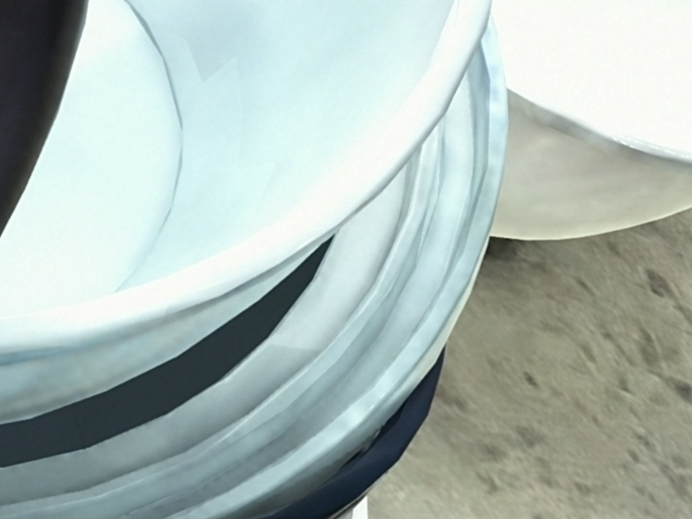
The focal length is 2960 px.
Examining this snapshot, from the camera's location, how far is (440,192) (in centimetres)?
39.8

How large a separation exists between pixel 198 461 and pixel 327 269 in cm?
3.7

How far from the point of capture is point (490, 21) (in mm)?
406

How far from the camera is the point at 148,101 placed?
0.400 metres

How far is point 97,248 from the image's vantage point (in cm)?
38.4

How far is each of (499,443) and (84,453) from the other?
0.545ft

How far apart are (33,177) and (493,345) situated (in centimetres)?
17.9

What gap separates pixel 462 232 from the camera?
0.394 meters

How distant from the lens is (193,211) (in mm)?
385

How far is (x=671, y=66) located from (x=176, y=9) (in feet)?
0.688

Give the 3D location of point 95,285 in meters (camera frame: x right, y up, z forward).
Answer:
(-0.032, -0.003, 0.380)

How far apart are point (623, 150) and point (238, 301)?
0.612 feet

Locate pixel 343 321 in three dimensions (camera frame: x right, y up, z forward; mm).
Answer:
(0, -8, 387)

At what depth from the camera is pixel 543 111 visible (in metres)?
0.500

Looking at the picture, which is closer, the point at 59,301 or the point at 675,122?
the point at 59,301

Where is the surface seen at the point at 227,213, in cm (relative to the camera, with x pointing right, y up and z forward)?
(-1.5, 0.6, 37.9)

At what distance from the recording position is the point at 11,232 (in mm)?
383

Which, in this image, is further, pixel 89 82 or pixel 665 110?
pixel 665 110

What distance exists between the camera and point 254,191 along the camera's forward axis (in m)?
0.377
